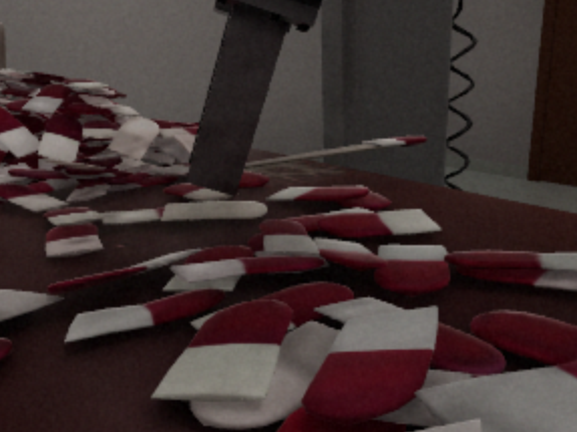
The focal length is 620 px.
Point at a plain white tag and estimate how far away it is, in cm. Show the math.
Location: (210, 207)
Opposite edges: (163, 211), (267, 208)
Size in the image = sqrt((267 - 163)^2 + (211 - 208)^2) = 104 px
Real size: about 5.0 cm
Depth = focal length * real size / size in the image = 620 * 5.0 / 104 = 29.8 cm
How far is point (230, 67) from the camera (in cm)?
24.9
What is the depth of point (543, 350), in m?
0.149
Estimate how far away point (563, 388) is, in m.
0.115
